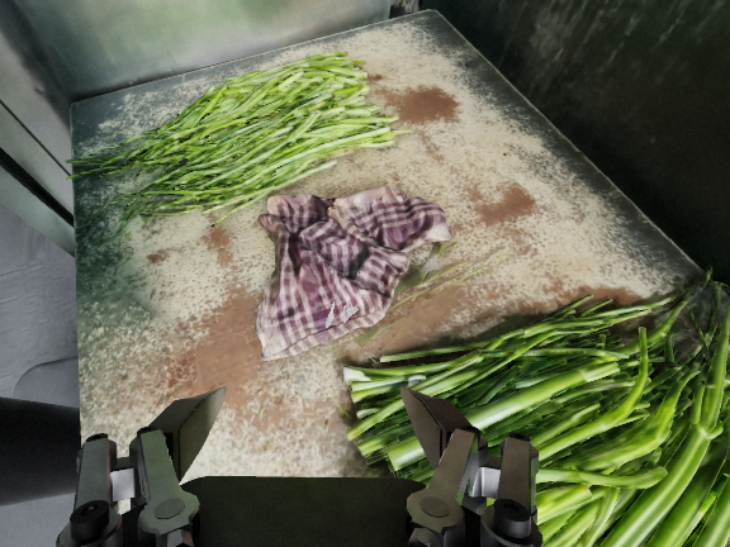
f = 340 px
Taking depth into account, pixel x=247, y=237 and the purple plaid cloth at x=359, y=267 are 13.8 centimetres apart.
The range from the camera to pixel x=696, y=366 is 35.7 centimetres.
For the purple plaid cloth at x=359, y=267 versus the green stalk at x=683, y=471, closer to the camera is the green stalk.
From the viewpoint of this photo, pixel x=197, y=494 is 7.4 centimetres away.
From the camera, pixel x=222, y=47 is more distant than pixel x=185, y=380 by 21.5 centimetres.
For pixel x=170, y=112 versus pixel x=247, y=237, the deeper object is pixel x=170, y=112.
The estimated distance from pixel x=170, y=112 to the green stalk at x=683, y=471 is 67.7 centimetres.
